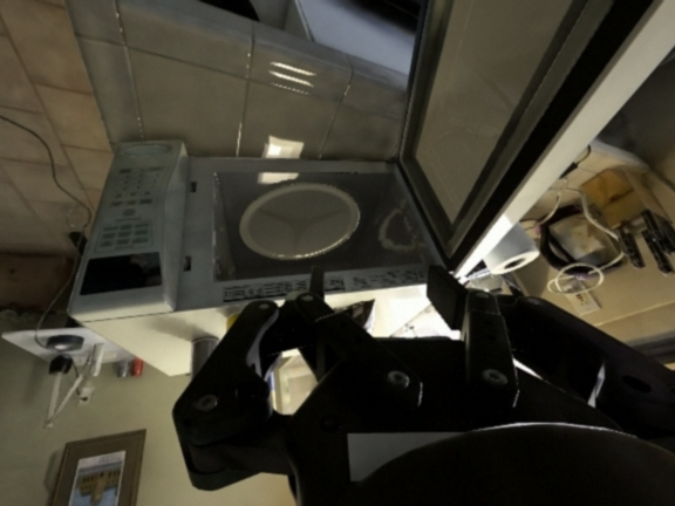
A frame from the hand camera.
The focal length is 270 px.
<question>Move the end effector until it points at the surface at x=379, y=117 — how far in each direction, sideways and vertical?</question>
<answer>0.071m to the right and 0.137m up, then it's aligned.</answer>
<question>Which do the jaws come closer to, the surface at x=595, y=120 or the surface at x=159, y=319?</question>
<answer>I'd say the surface at x=595, y=120.</answer>
